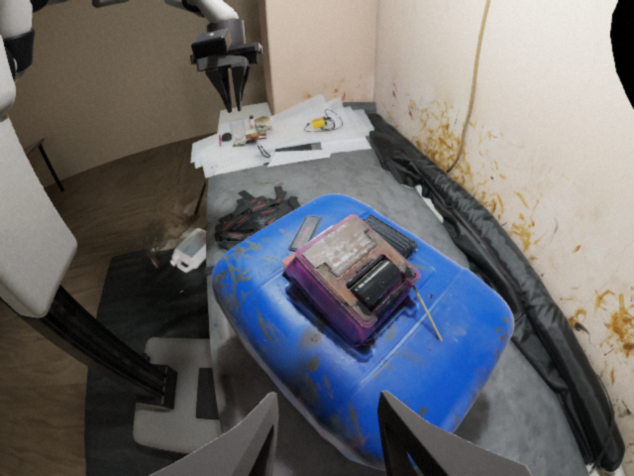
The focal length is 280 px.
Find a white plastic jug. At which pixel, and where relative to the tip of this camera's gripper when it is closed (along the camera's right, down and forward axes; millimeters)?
(192, 247), offset (-713, -19, 1355)

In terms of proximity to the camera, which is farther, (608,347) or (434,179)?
(434,179)

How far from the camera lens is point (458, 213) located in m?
0.661

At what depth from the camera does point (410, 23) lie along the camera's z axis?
0.697m

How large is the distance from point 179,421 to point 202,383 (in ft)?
0.586

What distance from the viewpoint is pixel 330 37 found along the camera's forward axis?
907 mm

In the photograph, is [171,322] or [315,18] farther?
[171,322]

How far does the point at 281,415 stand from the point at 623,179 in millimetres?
711

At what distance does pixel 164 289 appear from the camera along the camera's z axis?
53.85 inches

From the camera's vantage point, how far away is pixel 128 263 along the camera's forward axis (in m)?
1.495

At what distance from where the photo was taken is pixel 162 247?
5.222ft

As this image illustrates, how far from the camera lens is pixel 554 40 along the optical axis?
28.9 cm

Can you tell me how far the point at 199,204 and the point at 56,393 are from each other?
159.0cm

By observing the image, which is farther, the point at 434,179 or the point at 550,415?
the point at 434,179

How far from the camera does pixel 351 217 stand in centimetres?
27.6

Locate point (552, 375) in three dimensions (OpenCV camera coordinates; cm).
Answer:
(47.4, 27.7, 36.2)

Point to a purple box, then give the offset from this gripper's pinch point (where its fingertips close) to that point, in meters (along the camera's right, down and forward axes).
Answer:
(341,284), offset (0.015, -0.034, 0.125)

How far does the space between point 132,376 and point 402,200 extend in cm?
93.3

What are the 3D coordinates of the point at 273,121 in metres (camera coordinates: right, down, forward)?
(-0.185, -0.500, 1.104)

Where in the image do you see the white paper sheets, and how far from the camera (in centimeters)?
(211, 151), 95.8 centimeters
